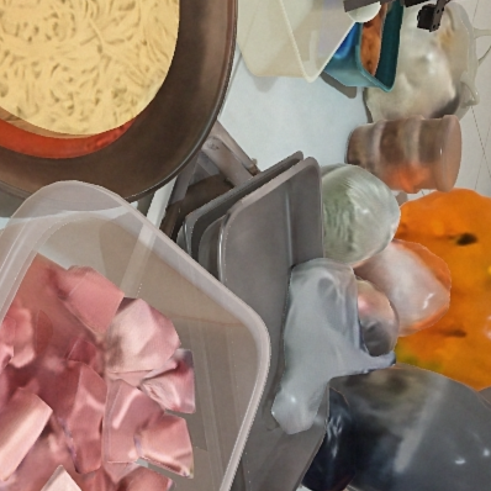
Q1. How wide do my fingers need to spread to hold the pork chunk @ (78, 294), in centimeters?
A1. 4.4 cm.

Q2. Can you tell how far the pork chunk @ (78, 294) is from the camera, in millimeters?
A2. 353 mm.

